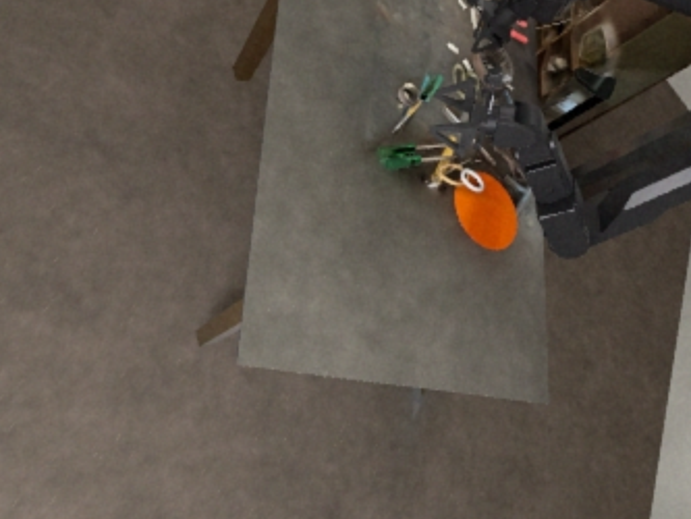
The point at (x=590, y=88) and the orange disc at (x=496, y=219) sit about 96 cm from each other.
The point at (x=660, y=138) and the point at (x=644, y=13) sit about 112 cm from each other.
The point at (x=559, y=115) and the point at (x=642, y=46) sit about 37 cm from each other.
The point at (x=555, y=212) and the point at (x=503, y=156) sit about 31 cm from each other.
The orange disc at (x=496, y=219) has a depth from the camera of 125 cm.
From the viewpoint of this photo, the point at (x=590, y=88) is 186 cm away.
